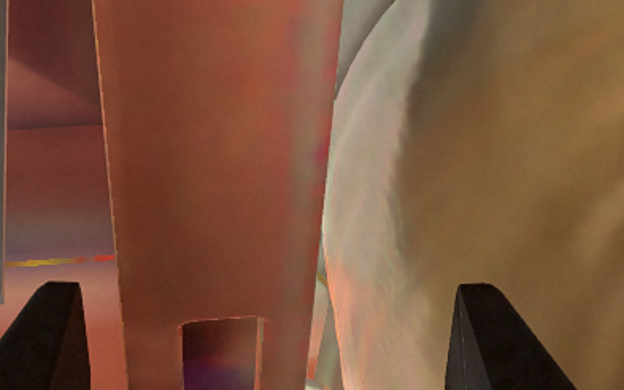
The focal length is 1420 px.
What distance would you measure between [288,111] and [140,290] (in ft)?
0.07

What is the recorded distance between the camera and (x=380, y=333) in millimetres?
210

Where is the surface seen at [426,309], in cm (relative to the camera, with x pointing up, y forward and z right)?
(-1.6, 19.7, 1.6)

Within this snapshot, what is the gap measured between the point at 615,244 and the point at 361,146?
0.202 feet

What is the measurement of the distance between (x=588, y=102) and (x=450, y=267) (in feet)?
0.10

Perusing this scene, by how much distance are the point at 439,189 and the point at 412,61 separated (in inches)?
0.94

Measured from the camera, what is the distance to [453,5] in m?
0.21

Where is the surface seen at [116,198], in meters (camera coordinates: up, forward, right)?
(0.000, 0.092, -0.013)

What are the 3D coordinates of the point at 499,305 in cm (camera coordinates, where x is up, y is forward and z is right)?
(-0.9, 11.1, 1.4)

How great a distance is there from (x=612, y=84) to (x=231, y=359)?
2.75 inches

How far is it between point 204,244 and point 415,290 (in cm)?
10.6

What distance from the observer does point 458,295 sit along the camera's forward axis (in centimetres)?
11.6

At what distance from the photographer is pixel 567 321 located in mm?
173

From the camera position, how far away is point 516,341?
0.10 meters

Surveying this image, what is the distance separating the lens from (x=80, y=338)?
115 millimetres

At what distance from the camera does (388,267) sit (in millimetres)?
210

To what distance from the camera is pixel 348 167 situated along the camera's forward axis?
22.9cm

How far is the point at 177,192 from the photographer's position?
0.09 meters
